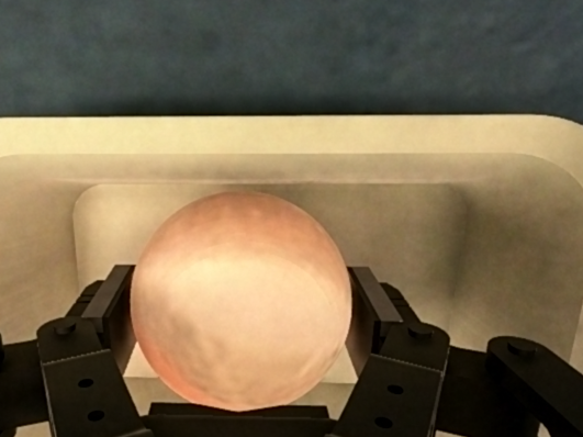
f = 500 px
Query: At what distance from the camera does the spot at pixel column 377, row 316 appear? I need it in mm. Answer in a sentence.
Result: Looking through the camera, the spot at pixel column 377, row 316 is about 120 millimetres away.
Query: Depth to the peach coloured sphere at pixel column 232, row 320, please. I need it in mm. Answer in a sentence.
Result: The estimated depth of the peach coloured sphere at pixel column 232, row 320 from the camera is 115 millimetres.
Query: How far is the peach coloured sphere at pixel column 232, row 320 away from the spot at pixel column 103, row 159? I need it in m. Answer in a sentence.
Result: From the peach coloured sphere at pixel column 232, row 320 to the spot at pixel column 103, row 159 it is 0.05 metres.
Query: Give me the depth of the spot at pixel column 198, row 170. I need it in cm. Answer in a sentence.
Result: The spot at pixel column 198, row 170 is at a depth of 13 centimetres.
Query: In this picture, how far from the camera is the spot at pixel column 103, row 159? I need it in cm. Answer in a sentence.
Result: The z-distance from the camera to the spot at pixel column 103, row 159 is 12 centimetres.
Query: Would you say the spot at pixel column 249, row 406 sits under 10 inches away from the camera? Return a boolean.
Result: True
